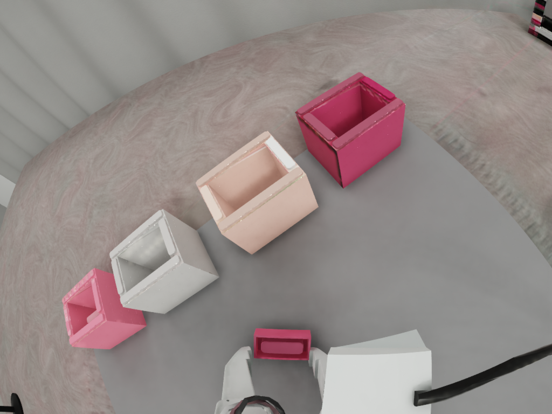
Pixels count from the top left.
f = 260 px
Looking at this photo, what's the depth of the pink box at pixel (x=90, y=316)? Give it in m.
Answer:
Around 0.165 m.
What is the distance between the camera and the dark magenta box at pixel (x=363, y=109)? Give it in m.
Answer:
Around 0.199 m.
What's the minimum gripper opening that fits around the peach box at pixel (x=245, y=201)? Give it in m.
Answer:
Around 0.062 m.
